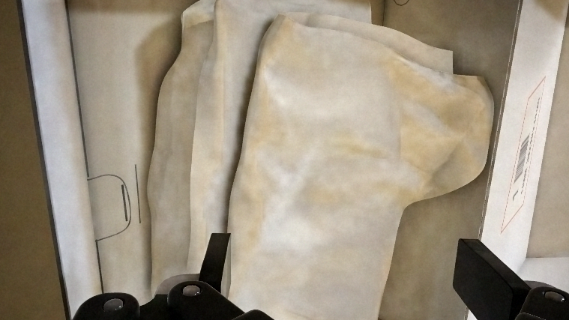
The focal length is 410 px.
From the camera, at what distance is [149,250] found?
0.35 metres

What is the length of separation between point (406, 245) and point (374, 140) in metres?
0.17

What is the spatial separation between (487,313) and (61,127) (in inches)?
8.24

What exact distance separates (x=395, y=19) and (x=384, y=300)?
0.31 metres

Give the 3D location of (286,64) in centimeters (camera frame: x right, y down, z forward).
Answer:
(0.1, -6.2, 26.9)

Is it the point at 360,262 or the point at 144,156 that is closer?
the point at 144,156

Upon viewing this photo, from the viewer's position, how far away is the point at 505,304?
0.414 feet

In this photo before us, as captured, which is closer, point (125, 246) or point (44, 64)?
point (44, 64)

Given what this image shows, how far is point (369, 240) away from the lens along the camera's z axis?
0.38m

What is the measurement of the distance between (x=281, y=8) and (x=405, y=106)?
0.419ft

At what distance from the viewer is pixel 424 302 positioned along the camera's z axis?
43.1 centimetres

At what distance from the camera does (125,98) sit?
0.30 metres

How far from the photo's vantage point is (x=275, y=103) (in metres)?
0.27

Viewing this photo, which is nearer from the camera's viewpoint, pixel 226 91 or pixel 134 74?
pixel 226 91

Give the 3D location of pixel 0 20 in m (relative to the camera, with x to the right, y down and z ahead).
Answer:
(-0.179, -0.088, 0.260)

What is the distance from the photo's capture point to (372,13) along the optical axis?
41.6 centimetres

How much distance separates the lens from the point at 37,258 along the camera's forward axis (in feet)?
1.00
